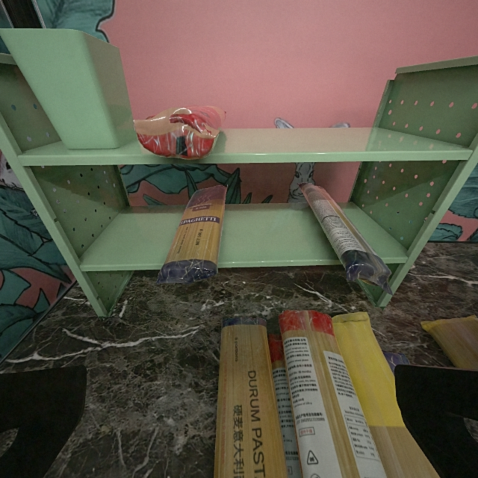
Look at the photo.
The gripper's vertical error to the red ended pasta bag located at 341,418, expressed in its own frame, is 10.8 cm down.
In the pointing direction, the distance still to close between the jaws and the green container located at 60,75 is 10.6 cm.
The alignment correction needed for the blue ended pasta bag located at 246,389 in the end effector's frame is 0.7 cm right and 11.0 cm down.
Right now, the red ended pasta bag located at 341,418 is 21.3 cm from the gripper tips.
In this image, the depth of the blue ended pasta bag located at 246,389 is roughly 25.5 cm.
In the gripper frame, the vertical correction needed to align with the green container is 21.2 cm up.
